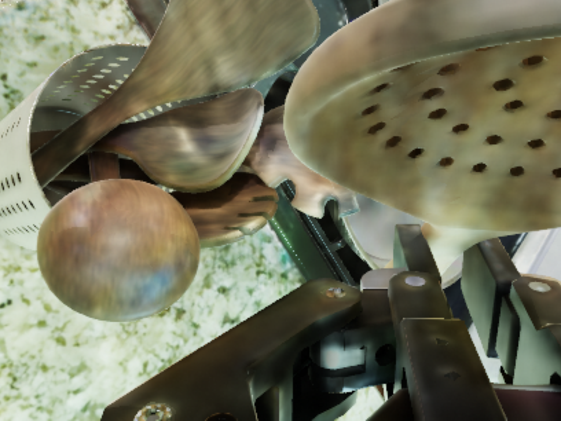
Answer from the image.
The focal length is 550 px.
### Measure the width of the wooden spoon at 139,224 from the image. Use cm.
7.4 cm

